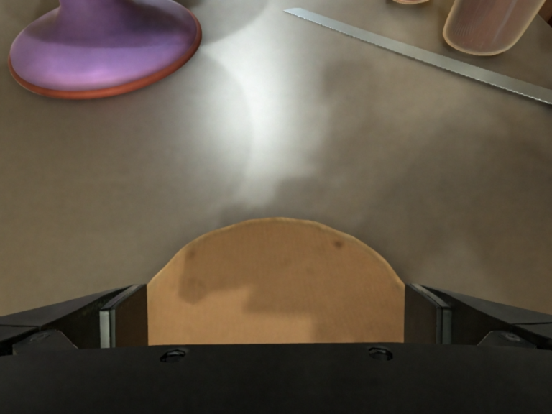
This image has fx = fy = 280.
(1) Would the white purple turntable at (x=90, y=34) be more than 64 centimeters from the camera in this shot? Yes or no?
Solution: No
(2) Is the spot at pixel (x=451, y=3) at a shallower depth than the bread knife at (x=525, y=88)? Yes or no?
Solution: No
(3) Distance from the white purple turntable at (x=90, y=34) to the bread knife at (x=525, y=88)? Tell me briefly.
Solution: Around 44.1 centimeters, point to point.
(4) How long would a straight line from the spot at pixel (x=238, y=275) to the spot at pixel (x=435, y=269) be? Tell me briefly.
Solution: ~12.9 centimeters
